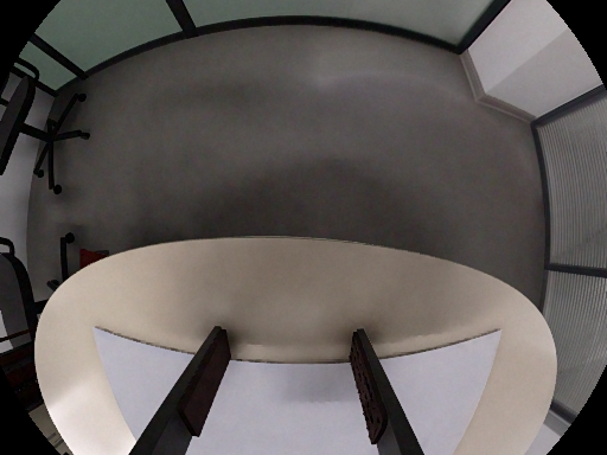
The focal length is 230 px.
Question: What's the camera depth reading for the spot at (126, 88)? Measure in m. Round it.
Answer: 0.80 meters

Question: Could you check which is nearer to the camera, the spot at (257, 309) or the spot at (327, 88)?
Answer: The spot at (257, 309)

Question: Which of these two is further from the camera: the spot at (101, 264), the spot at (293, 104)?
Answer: The spot at (293, 104)

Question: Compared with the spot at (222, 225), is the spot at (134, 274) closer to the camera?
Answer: Yes

